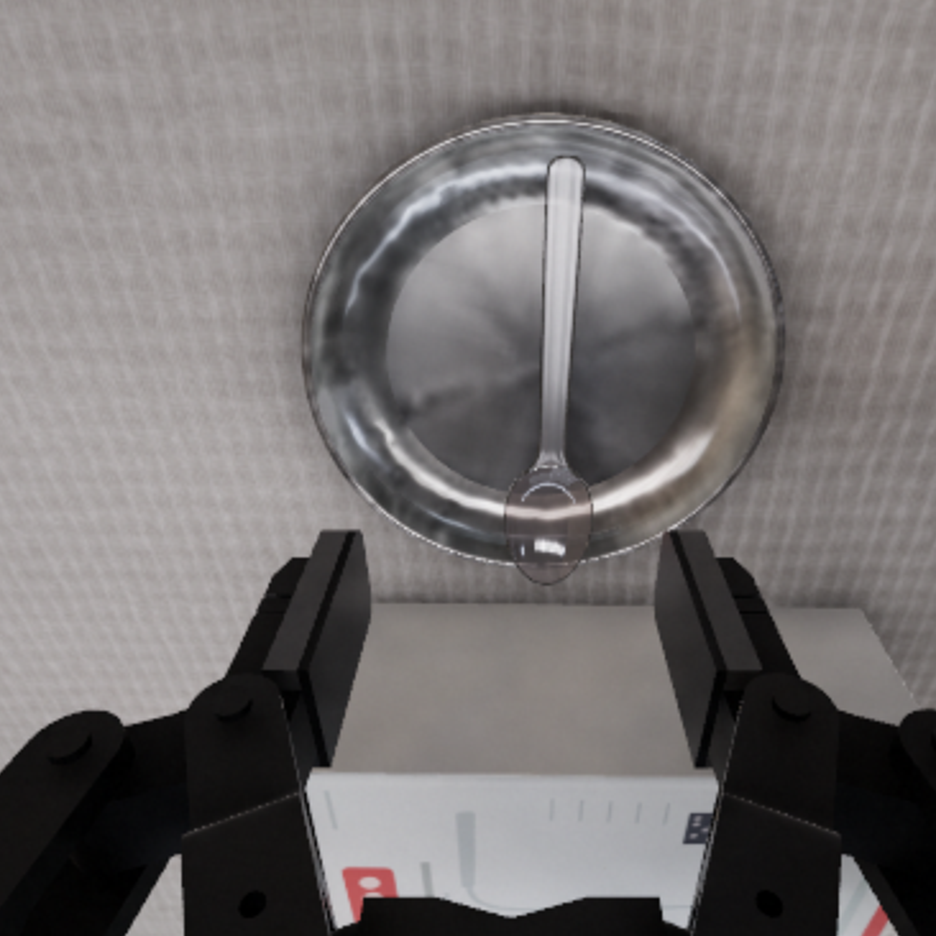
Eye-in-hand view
The left/right gap between the gripper fingers and the clear spoon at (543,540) measures 10 mm right.
In the photo, the surface at (292,369) is found to the left of the gripper.
With respect to the gripper tips, the lateral displacement of the surface at (257,54) is 64 mm left.
